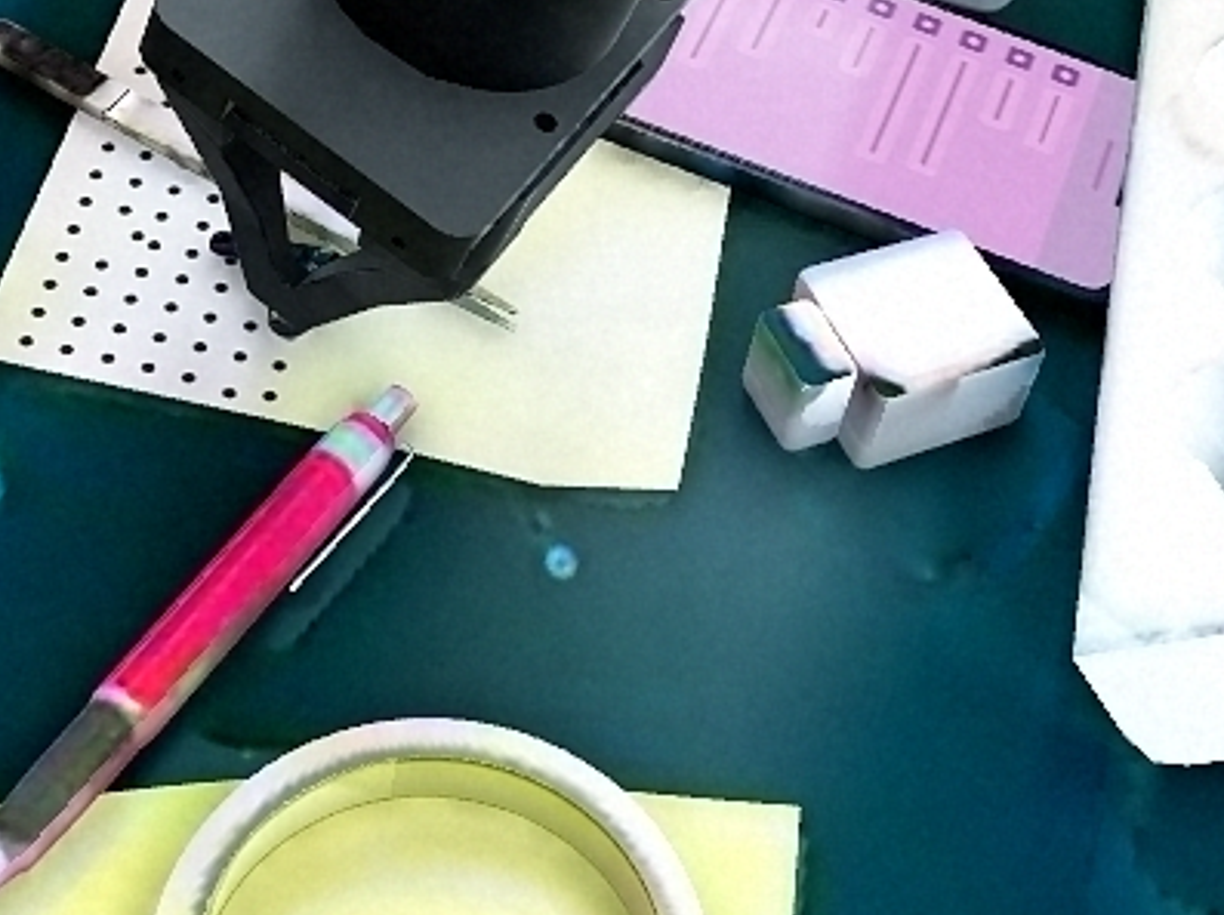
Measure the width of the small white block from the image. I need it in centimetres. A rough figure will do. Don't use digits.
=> six centimetres
